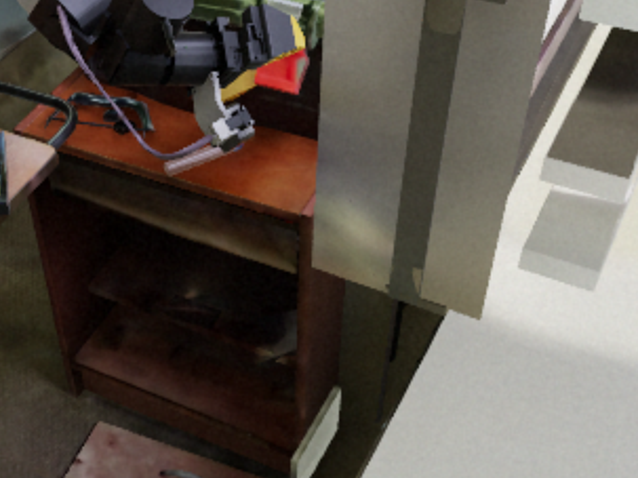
1. Is the spot at pixel (x=287, y=78) nearer to the camera than the spot at pixel (x=11, y=180), or the other way round?
the spot at pixel (x=11, y=180)
2. Need depth of the spot at pixel (x=49, y=121) from the camera.
Roughly 1.25 m from the viewpoint.
3. Is the spot at pixel (x=226, y=137) further back in the scene than the spot at pixel (x=175, y=93)?
nope
4. Distance from the spot at pixel (x=175, y=93) to the spot at pixel (x=287, y=78)?
Just about 0.20 m.
5. From the camera, how far is the spot at pixel (x=278, y=165)?
Looks like 1.22 m.
6. please estimate depth for the spot at pixel (x=217, y=167)
Maybe 1.22 m.
